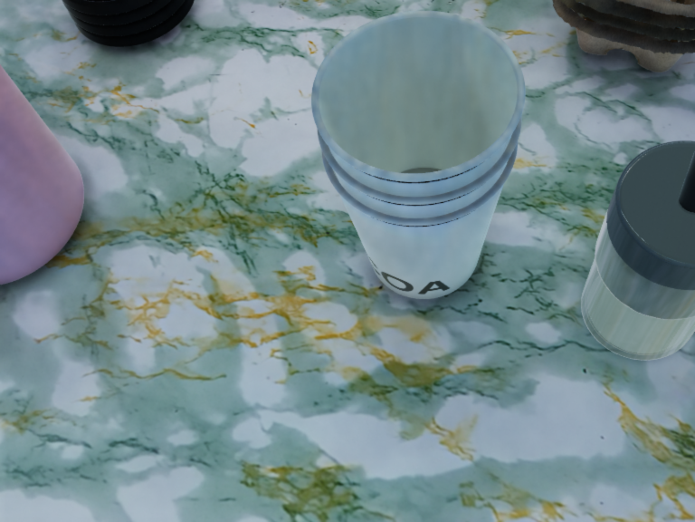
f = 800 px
So how much further back is the black lid at pixel (97, 19) than the clear jar at pixel (613, 305), then?
A: 101 mm B: 66 mm C: 153 mm

C

Give an estimate of the distance between the paper cup at pixel (390, 71) and the spot at (85, 29).
A: 275 mm B: 506 mm

A

Hey, which is nearer the camera, the spot at (513, 499) or the spot at (147, 166)?
A: the spot at (513, 499) B: the spot at (147, 166)

A

i need the depth for the spot at (183, 267)
A: 469 mm B: 927 mm C: 238 mm

A

please estimate depth for the paper cup at pixel (390, 71)
A: 374 mm B: 207 mm

A

